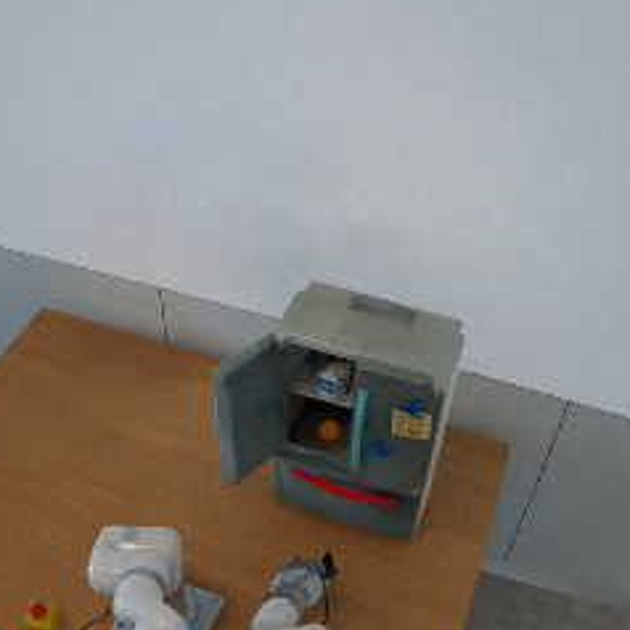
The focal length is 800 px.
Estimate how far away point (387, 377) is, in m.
1.575
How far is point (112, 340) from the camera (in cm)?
249.9
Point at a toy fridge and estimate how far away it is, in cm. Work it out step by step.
Pixel: (276, 395)
Endpoints: (214, 370), (444, 433)
Size in pixels = √((444 - 214)² + (433 - 370)²) = 238 px
True size ≈ 51.3 cm
Distance from the camera = focal length × true size / size in pixels = 800 × 51.3 / 238 = 172.4 cm
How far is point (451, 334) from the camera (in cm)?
165.5
